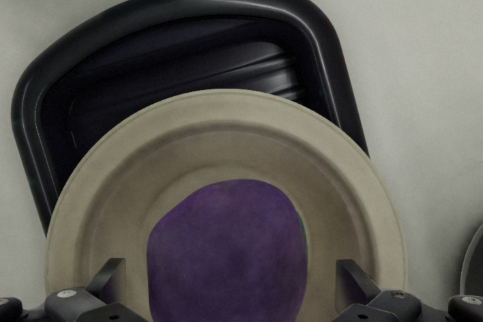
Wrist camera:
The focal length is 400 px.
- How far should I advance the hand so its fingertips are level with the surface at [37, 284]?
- 0.03 metres
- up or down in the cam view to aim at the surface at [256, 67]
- up
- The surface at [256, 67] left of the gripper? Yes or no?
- no
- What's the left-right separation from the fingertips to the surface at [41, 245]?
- left by 0.10 metres
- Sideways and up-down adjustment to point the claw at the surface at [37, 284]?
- left by 0.10 metres, down by 0.02 metres
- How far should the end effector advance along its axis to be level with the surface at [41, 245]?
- 0.03 metres
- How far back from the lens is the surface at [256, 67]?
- 0.20 metres
